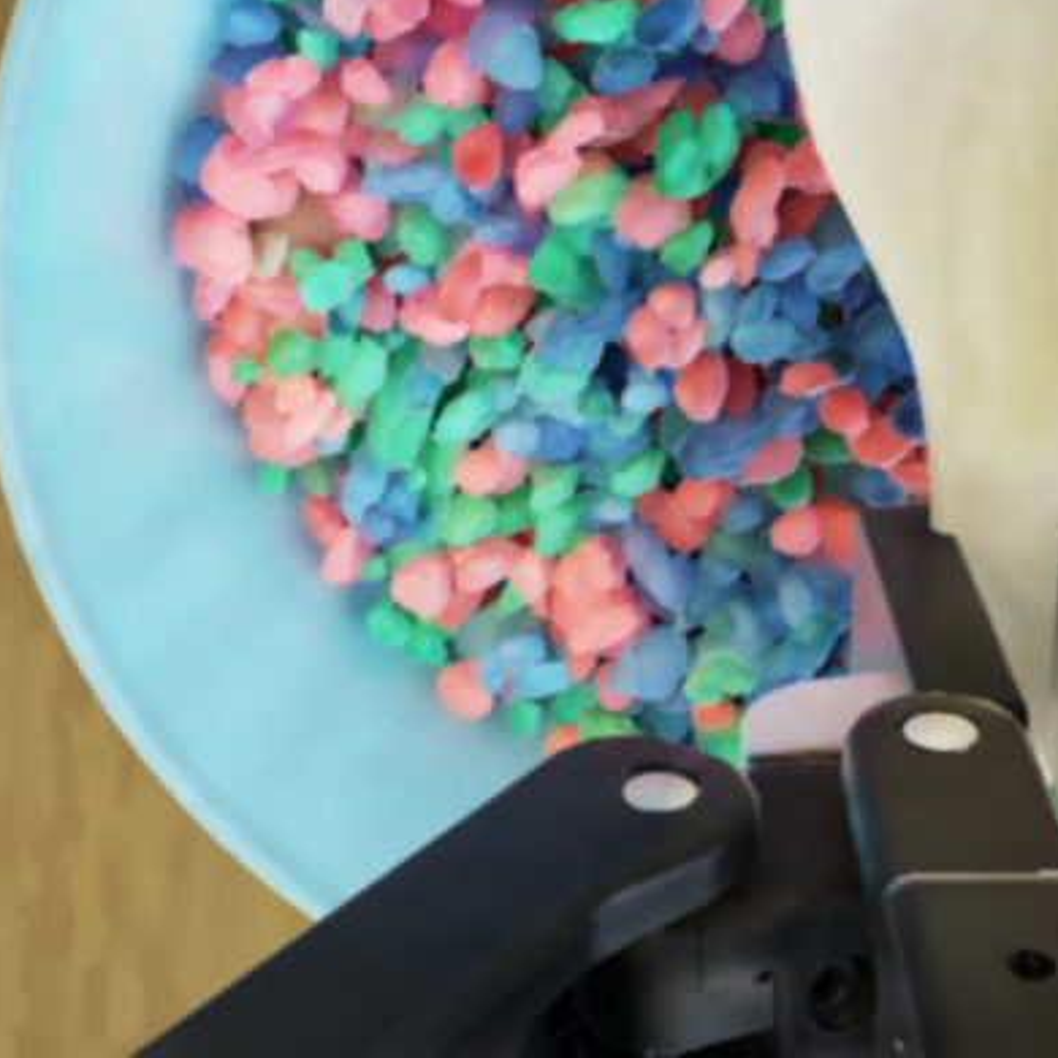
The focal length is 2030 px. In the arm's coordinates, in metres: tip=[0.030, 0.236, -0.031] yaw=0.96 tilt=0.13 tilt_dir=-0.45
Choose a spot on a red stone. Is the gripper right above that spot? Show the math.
Red stone: at (766, 191)
Going straight down, the gripper lands at: (888, 343)
Gap right in the picture ≈ -0.015 m
Gap up in the picture ≈ 0.019 m
Picture right, in the arm's axes = (cos(yaw), sin(yaw)) = (cos(0.96), sin(0.96)) = (0.574, 0.819)
Picture up, in the arm's axes = (-sin(yaw), cos(yaw)) = (-0.819, 0.574)
Move = gap right × picture right + gap up × picture up = -0.015 × (0.574, 0.819) + 0.019 × (-0.819, 0.574) = (-0.024, -0.001) m
New position = tip + move = (0.030, 0.236) + (-0.024, -0.001) = (0.006, 0.235) m
Length of the move = √((-0.024)² + (-0.001)²) = 0.024 m
Lined up (within 0.02 m)? 0.024 ≥ 0.02, so no
